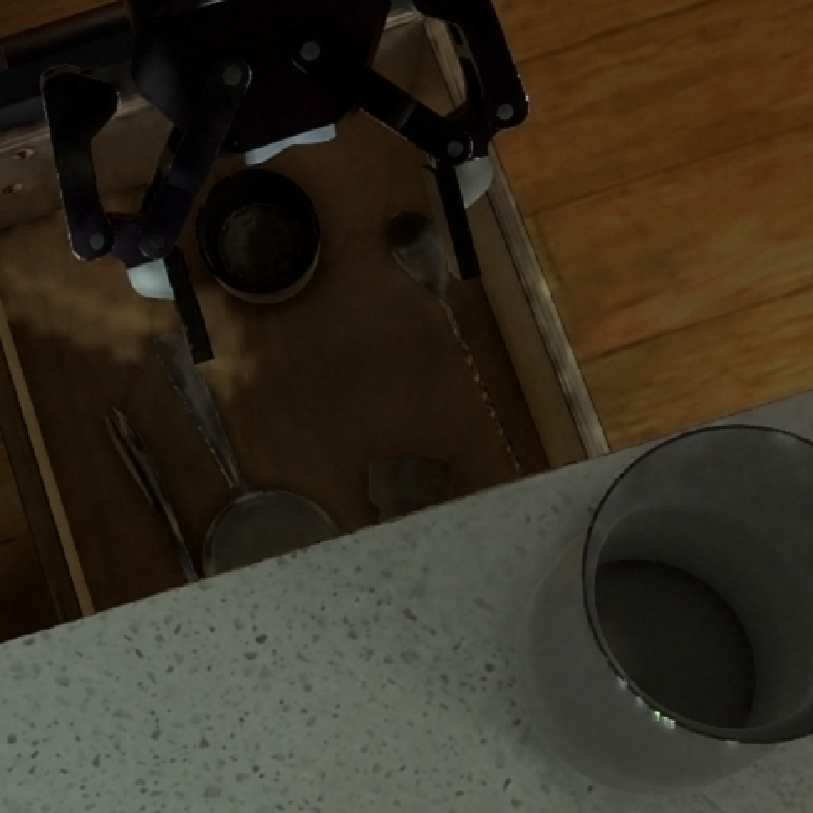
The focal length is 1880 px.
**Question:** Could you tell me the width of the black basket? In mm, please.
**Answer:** 63 millimetres

